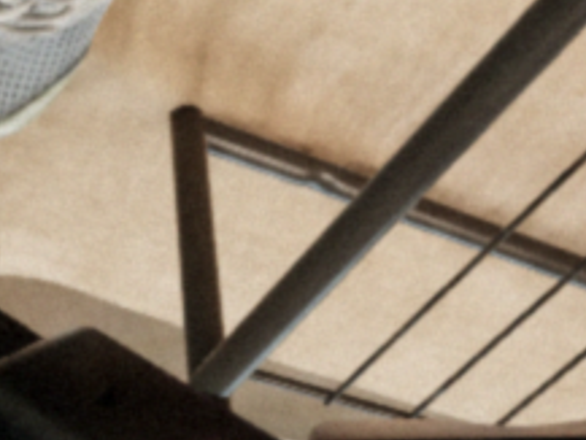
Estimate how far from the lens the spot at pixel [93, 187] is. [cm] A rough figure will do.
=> ~57 centimetres
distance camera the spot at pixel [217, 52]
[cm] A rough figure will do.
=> ~52 centimetres
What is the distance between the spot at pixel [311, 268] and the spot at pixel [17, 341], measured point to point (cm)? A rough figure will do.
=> ~30 centimetres
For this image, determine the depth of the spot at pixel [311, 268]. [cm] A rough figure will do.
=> ~40 centimetres
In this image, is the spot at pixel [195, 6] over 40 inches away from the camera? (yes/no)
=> No
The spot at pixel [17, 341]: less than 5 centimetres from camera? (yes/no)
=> No
